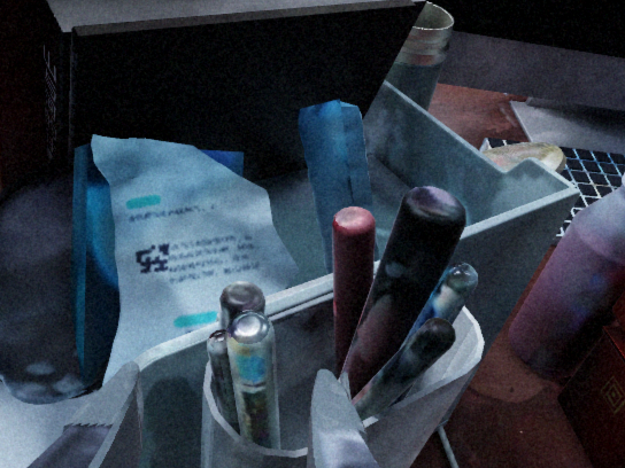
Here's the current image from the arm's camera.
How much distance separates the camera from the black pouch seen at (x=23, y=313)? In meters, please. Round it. Approx. 0.22 meters.
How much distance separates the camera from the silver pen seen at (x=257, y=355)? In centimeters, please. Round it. Approx. 12 centimeters.
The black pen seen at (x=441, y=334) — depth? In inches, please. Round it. Approx. 5 inches.
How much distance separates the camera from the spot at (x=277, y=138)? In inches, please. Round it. Approx. 12 inches.
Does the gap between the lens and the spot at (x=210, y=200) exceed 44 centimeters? No.
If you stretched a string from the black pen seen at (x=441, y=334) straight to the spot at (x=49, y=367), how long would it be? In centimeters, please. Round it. Approx. 14 centimeters.
